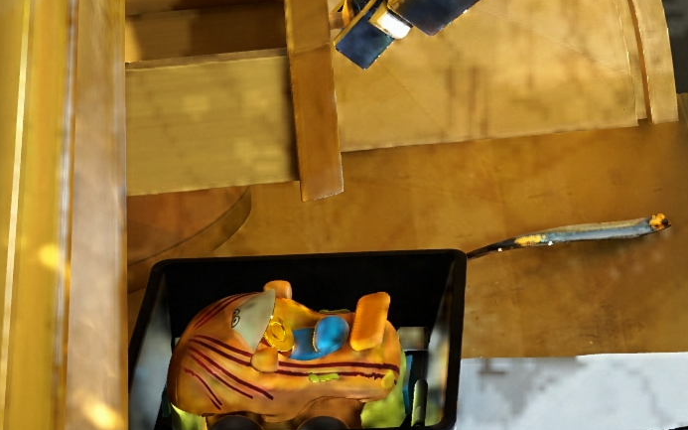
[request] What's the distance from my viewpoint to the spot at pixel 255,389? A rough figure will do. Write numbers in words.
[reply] One hundred fifty-nine centimetres.
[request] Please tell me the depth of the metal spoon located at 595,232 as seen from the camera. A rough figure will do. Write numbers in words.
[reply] One hundred seventy-eight centimetres.
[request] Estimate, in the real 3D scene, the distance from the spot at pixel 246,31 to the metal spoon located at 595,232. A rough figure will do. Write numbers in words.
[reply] Twenty-four centimetres.
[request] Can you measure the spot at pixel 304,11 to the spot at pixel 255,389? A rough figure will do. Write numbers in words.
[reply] Nineteen centimetres.
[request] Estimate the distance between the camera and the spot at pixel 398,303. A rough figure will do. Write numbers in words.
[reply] One hundred sixty-nine centimetres.
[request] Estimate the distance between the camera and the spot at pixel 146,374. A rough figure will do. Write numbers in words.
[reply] One hundred sixty-four centimetres.
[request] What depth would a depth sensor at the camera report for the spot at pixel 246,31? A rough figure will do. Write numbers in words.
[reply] One hundred sixty-seven centimetres.
